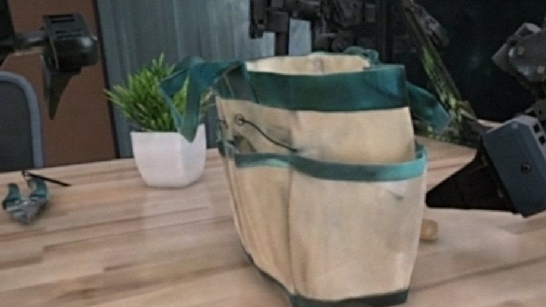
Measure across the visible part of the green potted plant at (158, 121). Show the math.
Real span ≈ 14.5 cm
Opposite edges: (135, 74), (188, 183)
Span in the image = √((188 − 135)² + (183 − 74)²) = 121 px
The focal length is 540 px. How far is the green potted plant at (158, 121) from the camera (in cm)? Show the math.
Depth = focal length × real span / span in the image = 540 × 14.5 / 121 = 64.7 cm
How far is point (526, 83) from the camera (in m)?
0.38
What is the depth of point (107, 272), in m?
0.41
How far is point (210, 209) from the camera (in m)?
0.56
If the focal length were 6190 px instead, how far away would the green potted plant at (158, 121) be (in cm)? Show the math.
Depth = focal length × real span / span in the image = 6190 × 14.5 / 121 = 741.8 cm
